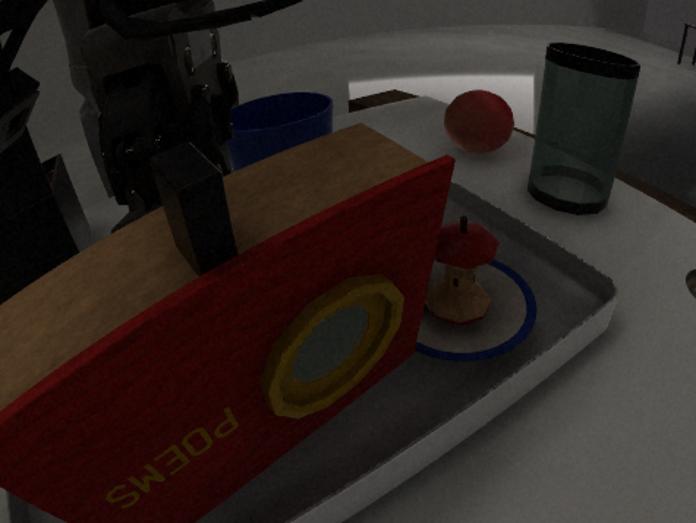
Q1. At what distance from the camera does the spot at column 258, row 465 appear? Answer in a sentence.
A1. The spot at column 258, row 465 has a depth from the camera of 17.2 centimetres.

Q2. If I'm looking through this camera, how far away is the apple core at column 447, row 301? Answer in a sentence.
A2. The estimated depth of the apple core at column 447, row 301 from the camera is 25.3 centimetres.

Q3. What's the distance to the spot at column 175, row 503 from the camera position? Answer in a sentence.
A3. In this image, the depth of the spot at column 175, row 503 is roughly 14.1 centimetres.

Q4. Which is nearer to us in this shot, the spot at column 5, row 276 or the red sphere at column 490, row 131? Answer in a sentence.
A4. Between the red sphere at column 490, row 131 and the spot at column 5, row 276, the nearer to the camera turns out to be the spot at column 5, row 276.

Q5. Please compute the straight-line distance between the spot at column 5, row 276 and the book-shaped box at column 223, row 293. Answer in a sentence.
A5. The distance separating the spot at column 5, row 276 and the book-shaped box at column 223, row 293 is roughly 32.9 centimetres.

